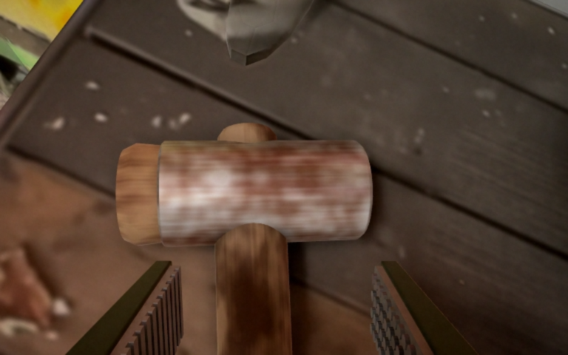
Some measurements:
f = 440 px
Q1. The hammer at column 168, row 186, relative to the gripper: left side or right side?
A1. left

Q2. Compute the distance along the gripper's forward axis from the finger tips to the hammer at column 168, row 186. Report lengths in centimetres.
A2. 4.6 centimetres

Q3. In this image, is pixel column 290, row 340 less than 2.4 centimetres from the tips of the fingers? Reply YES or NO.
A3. NO

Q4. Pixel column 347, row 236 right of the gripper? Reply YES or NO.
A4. YES

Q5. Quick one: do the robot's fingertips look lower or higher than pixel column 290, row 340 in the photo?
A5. higher

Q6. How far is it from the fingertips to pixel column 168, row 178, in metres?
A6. 0.070 metres

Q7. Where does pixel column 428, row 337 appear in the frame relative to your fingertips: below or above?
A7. below

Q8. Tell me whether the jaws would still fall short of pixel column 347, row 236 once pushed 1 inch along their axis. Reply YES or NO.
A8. YES

